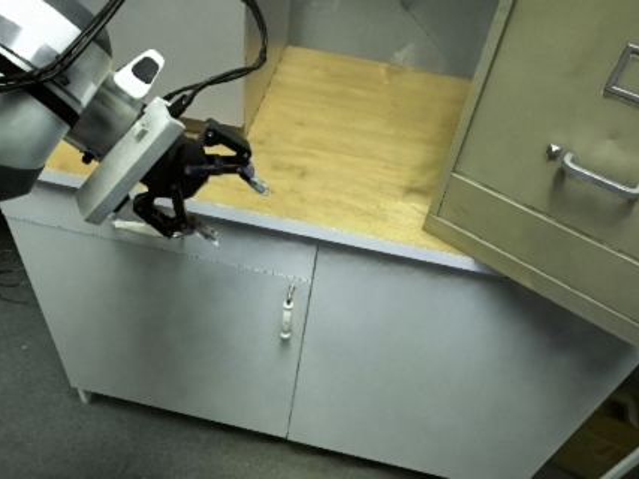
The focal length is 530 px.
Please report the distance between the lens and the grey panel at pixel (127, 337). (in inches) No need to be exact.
~48 in.
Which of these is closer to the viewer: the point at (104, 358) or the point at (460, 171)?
The point at (460, 171).
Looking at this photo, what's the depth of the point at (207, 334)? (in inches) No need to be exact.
~45 in.
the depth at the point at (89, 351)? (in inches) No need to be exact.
~51 in.
